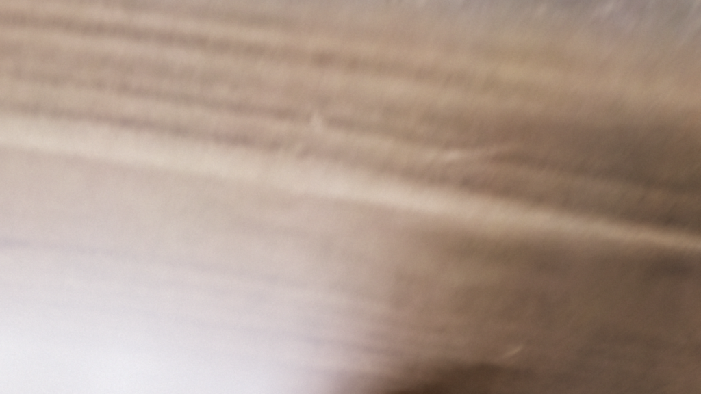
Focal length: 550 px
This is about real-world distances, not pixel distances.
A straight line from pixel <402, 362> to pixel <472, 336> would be 1.0 in long.
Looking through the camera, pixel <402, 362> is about 7.5 in away.
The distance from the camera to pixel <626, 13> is 8.3 in.
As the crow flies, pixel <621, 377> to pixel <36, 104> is 9.2 in.
